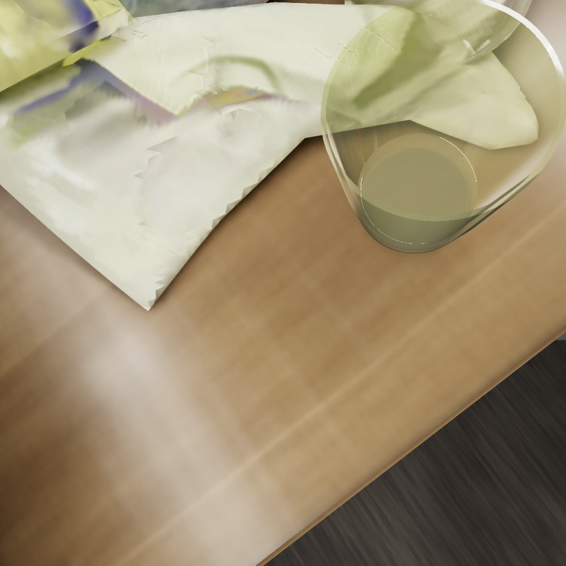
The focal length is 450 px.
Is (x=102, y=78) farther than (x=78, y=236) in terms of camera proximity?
No

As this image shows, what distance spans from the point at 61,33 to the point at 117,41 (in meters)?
0.03

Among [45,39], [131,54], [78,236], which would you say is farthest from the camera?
[78,236]

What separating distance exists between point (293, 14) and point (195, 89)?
0.06m

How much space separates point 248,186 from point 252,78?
0.179ft

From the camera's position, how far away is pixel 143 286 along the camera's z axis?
251mm

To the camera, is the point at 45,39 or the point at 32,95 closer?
the point at 45,39

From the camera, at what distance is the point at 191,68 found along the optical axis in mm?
225

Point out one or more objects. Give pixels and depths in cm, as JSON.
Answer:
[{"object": "drinking glass", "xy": [473, 101], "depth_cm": 18.8}]

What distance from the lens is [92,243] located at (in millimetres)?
251

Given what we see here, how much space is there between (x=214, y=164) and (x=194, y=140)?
16 millimetres

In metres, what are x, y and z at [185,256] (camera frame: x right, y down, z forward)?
(-0.055, -0.015, 0.252)

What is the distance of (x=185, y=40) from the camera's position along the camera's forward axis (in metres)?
0.23

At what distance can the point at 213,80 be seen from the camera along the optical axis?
0.759 ft

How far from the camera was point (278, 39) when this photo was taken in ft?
0.73

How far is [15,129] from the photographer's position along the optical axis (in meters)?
0.23

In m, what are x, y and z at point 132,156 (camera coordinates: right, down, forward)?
(-0.079, -0.067, 0.236)

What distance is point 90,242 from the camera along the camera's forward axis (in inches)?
9.88
